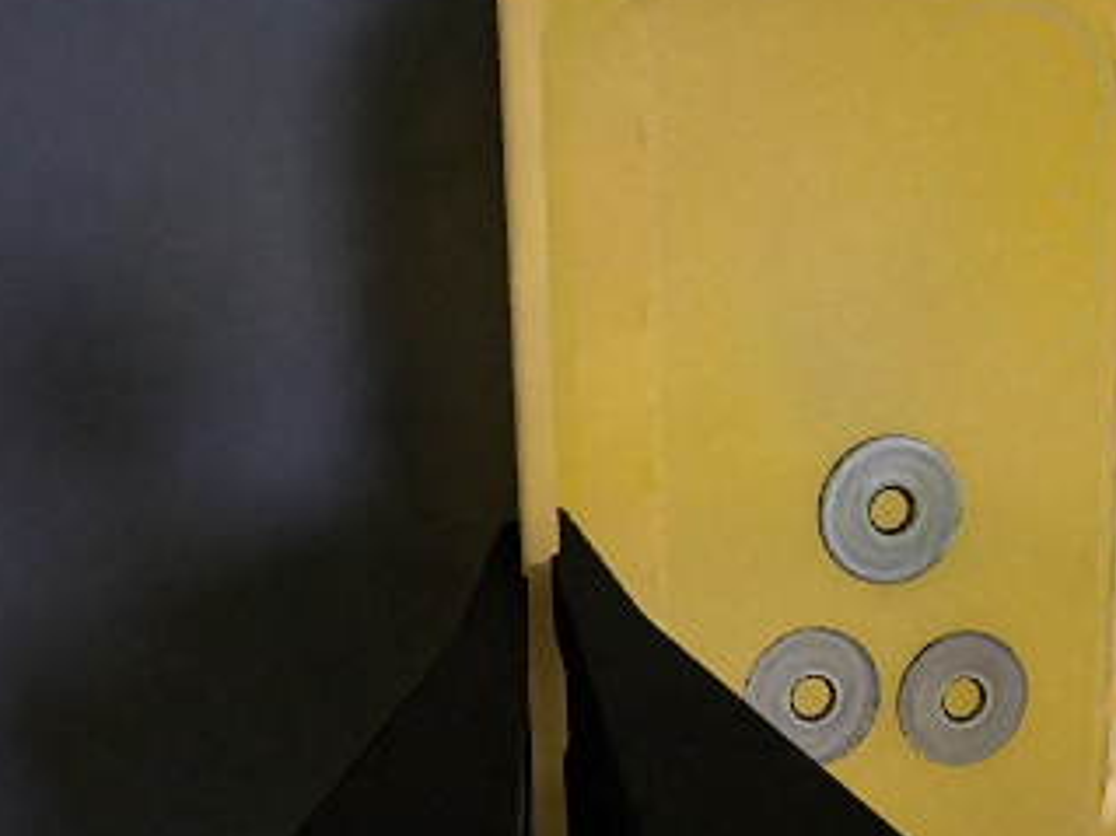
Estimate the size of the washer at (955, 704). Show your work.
Physical size: about 3.0 cm
Opposite edges: (913, 748), (1010, 650)
Size in the image = sqrt((1010 - 913)^2 + (748 - 650)^2) = 138 px
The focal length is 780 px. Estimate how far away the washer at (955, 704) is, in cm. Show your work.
Distance = focal length * physical size / size in the image = 780 * 3.0 / 138 = 17.0 cm
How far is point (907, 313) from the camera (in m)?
0.16
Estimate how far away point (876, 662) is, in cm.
17.0
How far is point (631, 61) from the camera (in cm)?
15.2
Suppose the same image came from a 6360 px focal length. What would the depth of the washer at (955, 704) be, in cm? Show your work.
Distance = focal length * physical size / size in the image = 6360 * 3.0 / 138 = 138.3 cm
